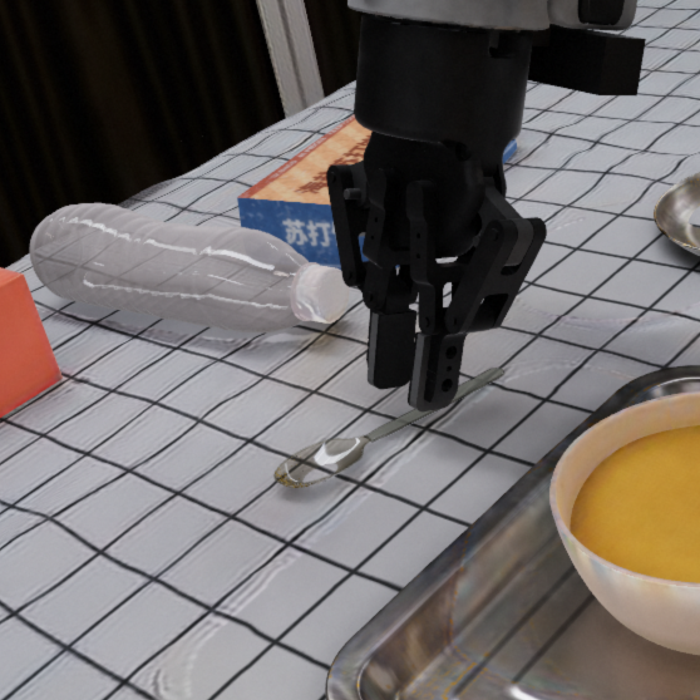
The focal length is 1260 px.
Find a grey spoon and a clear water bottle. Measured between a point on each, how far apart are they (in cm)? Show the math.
Grey spoon: at (340, 454), depth ≈ 60.0 cm
Clear water bottle: at (63, 243), depth ≈ 75.4 cm
Gap across the image ≈ 21.0 cm
Depth gap = 75.4 − 60.0 = 15.4 cm
Total distance = √(gap across the image² + depth gap²) = √(21.0² + 15.4²) = 26.0 cm
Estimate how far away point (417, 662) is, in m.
0.469
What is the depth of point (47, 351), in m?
0.706
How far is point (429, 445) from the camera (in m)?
0.596
